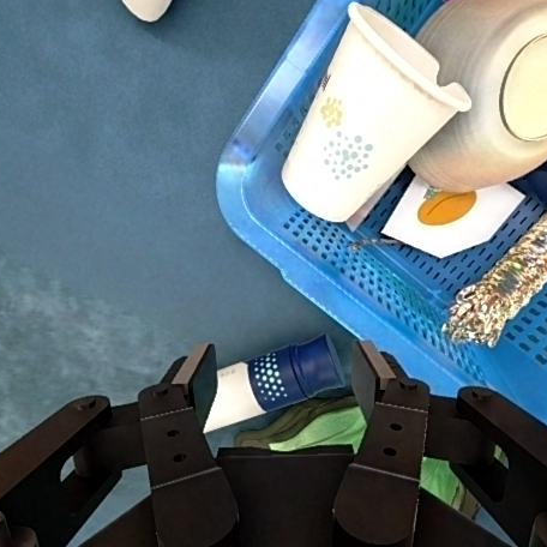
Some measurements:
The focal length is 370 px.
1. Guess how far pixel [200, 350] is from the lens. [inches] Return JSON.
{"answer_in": 5.5}
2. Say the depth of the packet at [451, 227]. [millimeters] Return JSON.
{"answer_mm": 286}
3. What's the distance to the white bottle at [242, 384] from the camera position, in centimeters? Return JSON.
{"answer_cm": 30.1}
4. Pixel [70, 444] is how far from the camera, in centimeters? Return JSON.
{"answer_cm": 8.6}
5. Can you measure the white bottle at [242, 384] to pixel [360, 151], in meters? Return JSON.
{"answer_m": 0.198}
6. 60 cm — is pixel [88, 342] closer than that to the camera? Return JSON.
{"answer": true}
